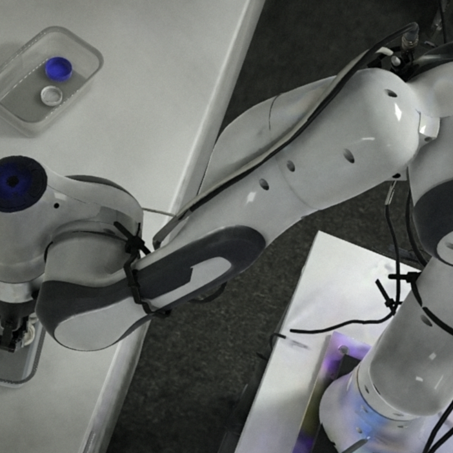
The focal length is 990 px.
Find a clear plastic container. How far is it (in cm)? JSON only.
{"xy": [17, 77], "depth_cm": 148.2}
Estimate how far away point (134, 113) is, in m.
1.499
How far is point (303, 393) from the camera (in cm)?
149.1
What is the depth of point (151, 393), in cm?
226.8
